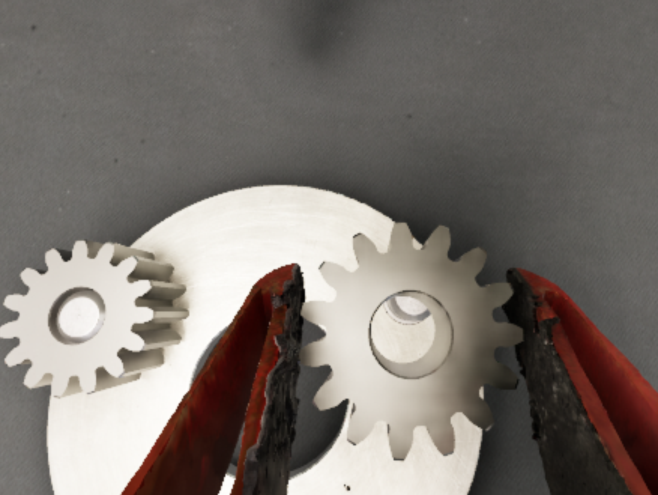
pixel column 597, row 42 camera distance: 17.1 cm
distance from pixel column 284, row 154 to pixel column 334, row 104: 2.7 cm
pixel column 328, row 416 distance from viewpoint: 16.5 cm
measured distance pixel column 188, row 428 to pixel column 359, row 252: 4.0 cm
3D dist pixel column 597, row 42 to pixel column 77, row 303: 20.5 cm
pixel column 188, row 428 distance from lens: 6.7 cm
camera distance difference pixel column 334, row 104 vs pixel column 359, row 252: 8.8 cm
